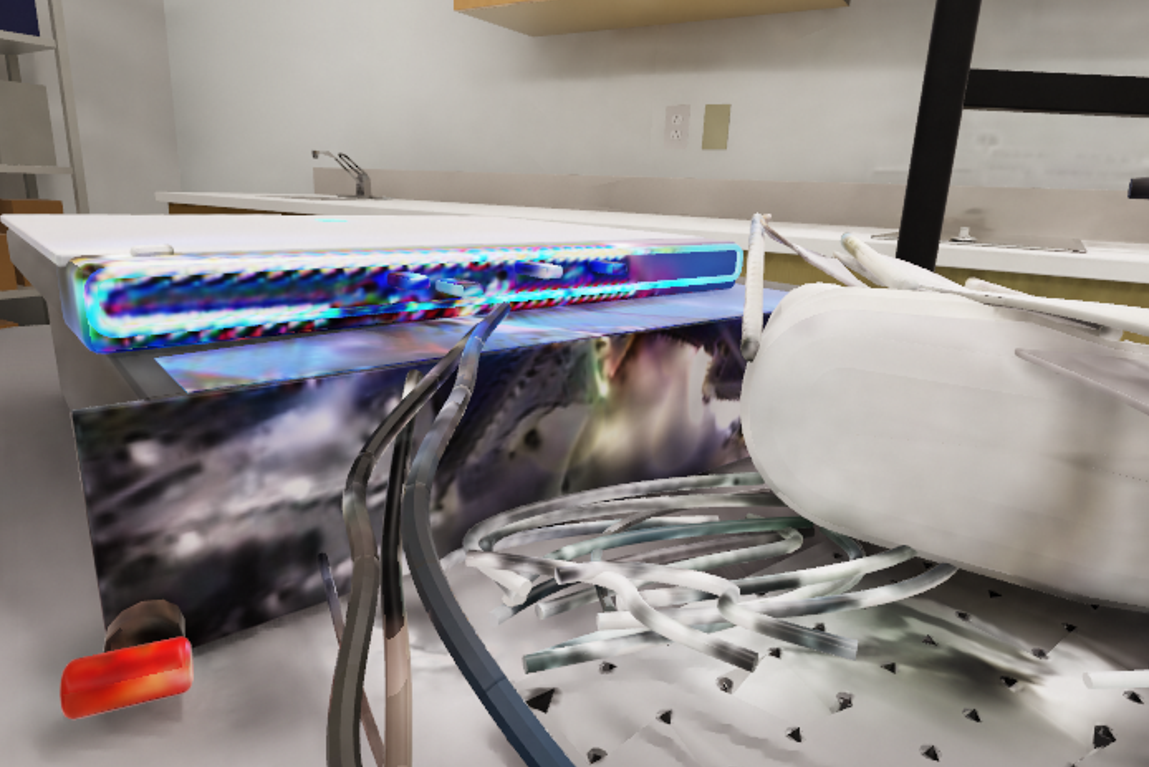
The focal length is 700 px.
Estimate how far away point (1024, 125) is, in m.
1.497
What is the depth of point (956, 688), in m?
0.218
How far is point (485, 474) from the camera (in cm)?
29.8
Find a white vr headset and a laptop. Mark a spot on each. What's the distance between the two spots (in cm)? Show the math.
White vr headset: at (936, 463), depth ~ 24.7 cm
Laptop: at (85, 275), depth ~ 24.4 cm
Gap in the image plane ~ 30.4 cm
Depth gap = 24.7 - 24.4 = 0.3 cm
Distance = sqrt(gap in the image plane**2 + depth gap**2) = sqrt(30.4**2 + 0.3**2) = 30.4 cm
